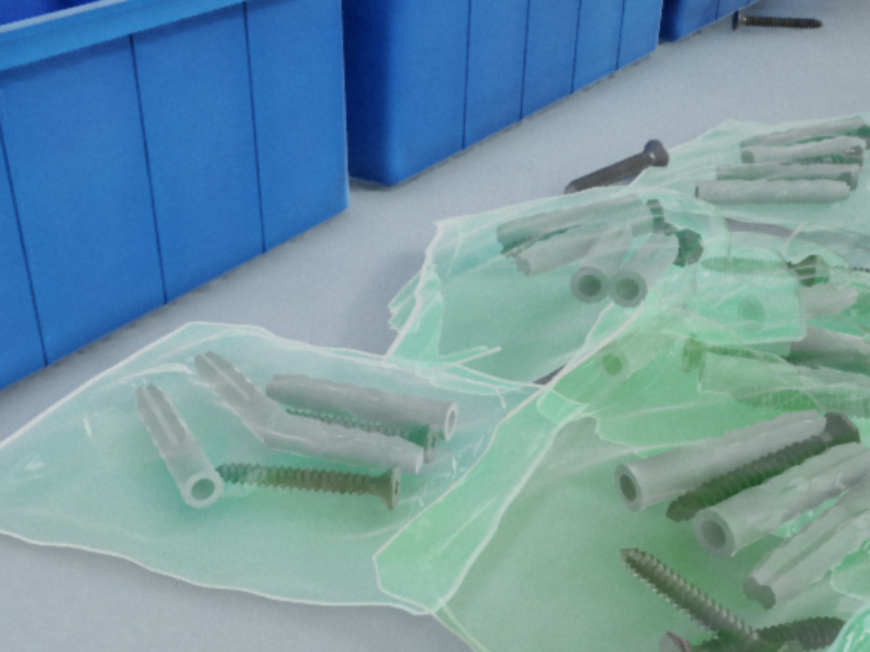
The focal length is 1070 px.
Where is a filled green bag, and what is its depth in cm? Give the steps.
Pixel: (597, 251)
Edge pixels: (387, 322), (735, 249)
Span in the image = √((735 - 387)² + (322 - 249)²) = 356 px
Physical span ≈ 5.7 cm
Depth = focal length · physical span / span in the image = 1070 · 5.7 / 356 = 17.1 cm
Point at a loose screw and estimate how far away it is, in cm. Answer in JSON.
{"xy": [657, 152], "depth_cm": 24.4}
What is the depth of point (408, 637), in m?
0.124
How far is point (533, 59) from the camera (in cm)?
27.6
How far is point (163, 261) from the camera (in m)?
0.194
